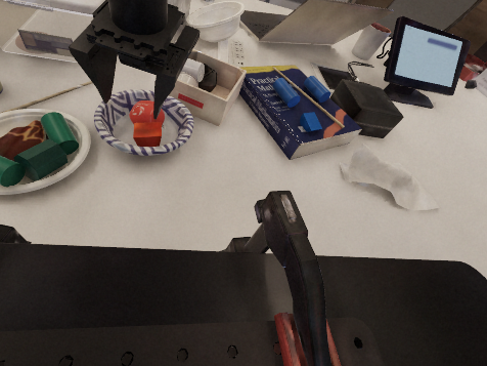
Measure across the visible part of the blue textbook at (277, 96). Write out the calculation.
Real size ≈ 25.5 cm
Edge pixels: (248, 66), (329, 148)
Size in the image = √((329 - 248)² + (148 - 66)²) = 115 px
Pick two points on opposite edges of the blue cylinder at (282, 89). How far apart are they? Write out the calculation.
Real size ≈ 6.5 cm
Edge pixels: (275, 81), (296, 104)
Size in the image = √((296 - 275)² + (104 - 81)²) = 31 px
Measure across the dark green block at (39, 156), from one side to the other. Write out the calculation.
Real size ≈ 3.8 cm
Edge pixels: (33, 146), (50, 173)
Size in the image = √((50 - 33)² + (173 - 146)²) = 32 px
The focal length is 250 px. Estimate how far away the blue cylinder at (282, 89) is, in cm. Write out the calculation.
Depth = focal length · real size / size in the image = 250 · 6.5 / 31 = 52.4 cm
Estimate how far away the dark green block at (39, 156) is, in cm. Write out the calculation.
Depth = focal length · real size / size in the image = 250 · 3.8 / 32 = 29.7 cm
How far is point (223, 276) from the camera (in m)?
0.16
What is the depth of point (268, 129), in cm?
50.2
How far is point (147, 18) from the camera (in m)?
0.24
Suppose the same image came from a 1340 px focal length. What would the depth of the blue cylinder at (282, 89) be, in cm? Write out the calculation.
Depth = focal length · real size / size in the image = 1340 · 6.5 / 31 = 281.0 cm
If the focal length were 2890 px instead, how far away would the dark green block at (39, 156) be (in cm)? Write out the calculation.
Depth = focal length · real size / size in the image = 2890 · 3.8 / 32 = 343.2 cm
